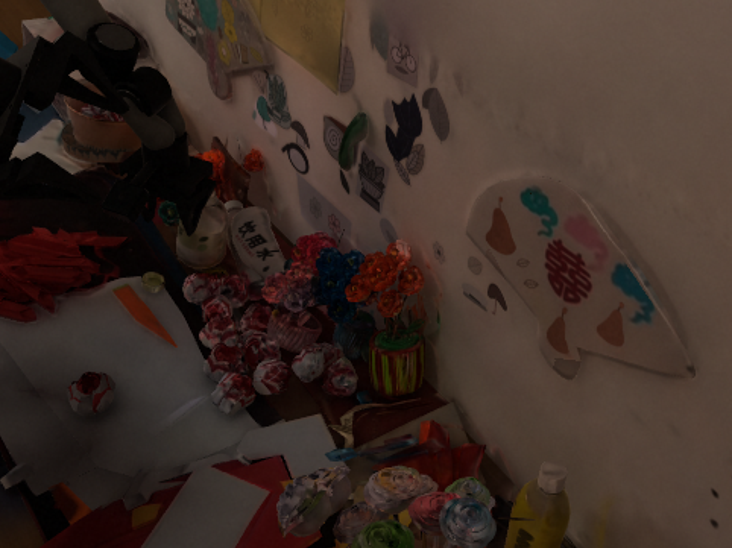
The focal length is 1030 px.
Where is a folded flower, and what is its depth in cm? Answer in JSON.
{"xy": [237, 398], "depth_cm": 127.6}
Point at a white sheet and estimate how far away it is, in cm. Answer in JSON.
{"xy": [183, 422], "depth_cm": 127.1}
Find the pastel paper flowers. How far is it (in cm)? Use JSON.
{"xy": [363, 533], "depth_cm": 90.6}
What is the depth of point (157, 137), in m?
1.266
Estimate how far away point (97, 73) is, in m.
0.869
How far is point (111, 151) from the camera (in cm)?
167.7
